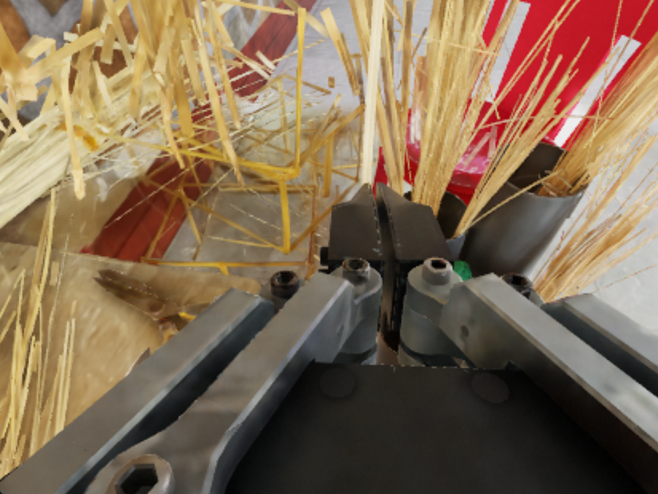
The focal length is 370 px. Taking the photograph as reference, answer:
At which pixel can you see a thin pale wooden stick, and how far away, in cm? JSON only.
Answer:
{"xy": [368, 148], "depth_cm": 12.2}

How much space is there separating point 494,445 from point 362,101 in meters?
0.743

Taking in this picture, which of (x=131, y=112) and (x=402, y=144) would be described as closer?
(x=131, y=112)

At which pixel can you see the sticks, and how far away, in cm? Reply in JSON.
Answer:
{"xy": [585, 145], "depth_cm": 40.3}

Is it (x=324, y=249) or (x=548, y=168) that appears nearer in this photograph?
(x=324, y=249)

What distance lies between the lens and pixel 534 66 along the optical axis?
28.00 inches

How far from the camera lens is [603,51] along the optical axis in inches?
23.77

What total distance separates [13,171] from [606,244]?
66.3 centimetres

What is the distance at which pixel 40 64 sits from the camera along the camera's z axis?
278mm

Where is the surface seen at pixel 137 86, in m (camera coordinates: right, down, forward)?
(-0.172, -0.144, 0.336)

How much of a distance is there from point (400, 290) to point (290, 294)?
2.8 centimetres

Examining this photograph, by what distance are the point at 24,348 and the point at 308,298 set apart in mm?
365

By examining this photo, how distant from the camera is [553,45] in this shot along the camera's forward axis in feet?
2.209

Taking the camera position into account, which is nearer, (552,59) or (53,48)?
(53,48)

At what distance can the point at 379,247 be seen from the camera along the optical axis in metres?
0.081

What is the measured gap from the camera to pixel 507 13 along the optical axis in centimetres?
33.6

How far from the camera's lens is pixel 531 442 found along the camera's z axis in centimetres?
4.2

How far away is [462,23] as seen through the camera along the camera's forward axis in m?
0.348

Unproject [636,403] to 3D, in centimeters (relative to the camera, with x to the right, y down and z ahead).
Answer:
(3.2, 1.6, 3.8)

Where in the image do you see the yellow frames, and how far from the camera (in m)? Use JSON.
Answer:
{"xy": [292, 172], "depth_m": 0.478}
